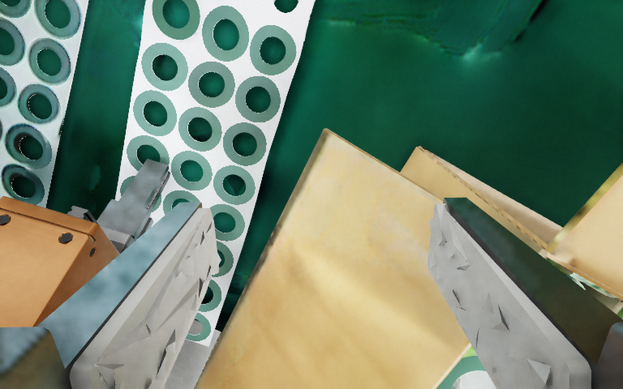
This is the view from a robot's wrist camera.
**Along the viewing direction, how far away is point (518, 44) in inches? No need to be exact.**
9

**which is deeper point (557, 192) or point (374, 328)**
point (557, 192)

**closer to camera: point (152, 16) or point (199, 168)?**
point (152, 16)

**what's the real distance point (199, 168) to point (117, 119)
[inches] No need to be exact.**
3

**what is distance of point (117, 119) to the camera
[inches] No need to be exact.**
10

**Tell me the distance between the camera and point (495, 267). [inches] No need to be exact.**
2

